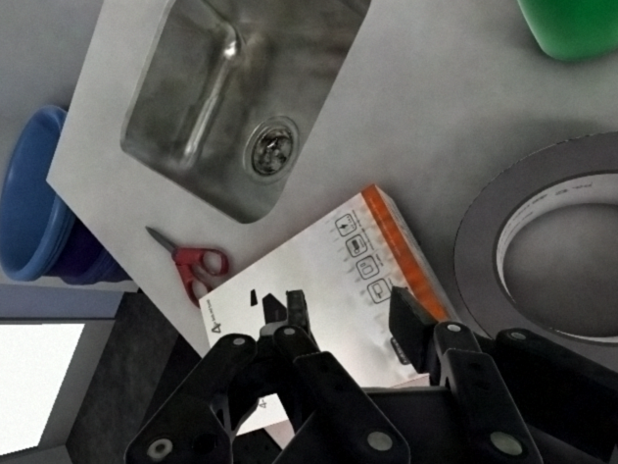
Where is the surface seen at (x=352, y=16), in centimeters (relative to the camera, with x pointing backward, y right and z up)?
(-44.6, 4.2, 25.5)

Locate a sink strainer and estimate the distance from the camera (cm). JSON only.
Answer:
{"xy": [279, 141], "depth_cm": 59.9}

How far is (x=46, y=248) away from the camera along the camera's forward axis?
78.3 cm

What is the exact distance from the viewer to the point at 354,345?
0.749 ft

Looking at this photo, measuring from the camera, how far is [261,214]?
539 millimetres

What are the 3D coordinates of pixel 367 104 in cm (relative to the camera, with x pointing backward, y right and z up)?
(-31.2, 4.4, 10.6)

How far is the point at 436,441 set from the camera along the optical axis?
3.08 inches

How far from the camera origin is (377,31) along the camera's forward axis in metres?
0.32

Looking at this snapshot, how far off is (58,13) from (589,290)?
1.16 meters

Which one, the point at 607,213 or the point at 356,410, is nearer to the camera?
the point at 356,410

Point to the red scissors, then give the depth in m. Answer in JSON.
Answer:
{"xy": [184, 264], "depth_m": 0.382}

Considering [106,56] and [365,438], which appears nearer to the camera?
[365,438]

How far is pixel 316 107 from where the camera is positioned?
53.7cm

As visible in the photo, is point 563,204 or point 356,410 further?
point 563,204

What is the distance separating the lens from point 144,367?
5.558 ft

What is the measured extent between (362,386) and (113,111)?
23.82 inches

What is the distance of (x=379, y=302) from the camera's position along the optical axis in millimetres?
226

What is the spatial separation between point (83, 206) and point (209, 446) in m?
0.64

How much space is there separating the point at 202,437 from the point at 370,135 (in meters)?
0.28
